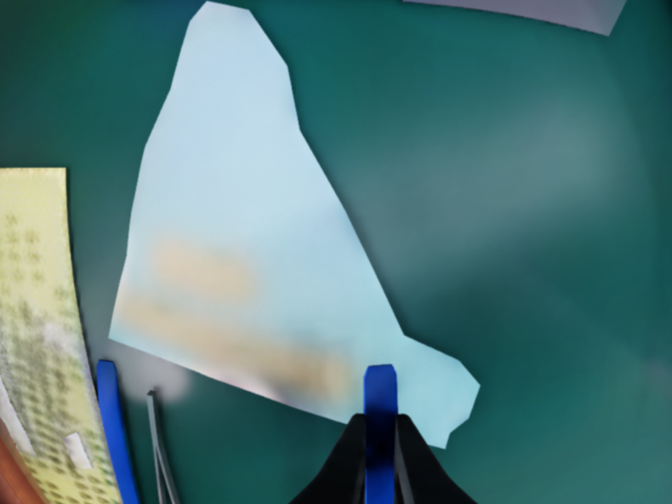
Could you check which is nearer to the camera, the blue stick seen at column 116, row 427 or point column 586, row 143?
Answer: Point column 586, row 143 is in front.
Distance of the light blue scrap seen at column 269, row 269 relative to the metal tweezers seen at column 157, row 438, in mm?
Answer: It's about 75 mm.
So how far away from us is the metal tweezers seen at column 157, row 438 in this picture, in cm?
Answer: The depth is 12.6 cm.
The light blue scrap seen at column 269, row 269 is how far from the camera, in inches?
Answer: Somewhere near 4.5 in.
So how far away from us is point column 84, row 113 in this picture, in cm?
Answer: It's 10.8 cm away.
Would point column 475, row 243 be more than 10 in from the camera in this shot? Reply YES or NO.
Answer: NO
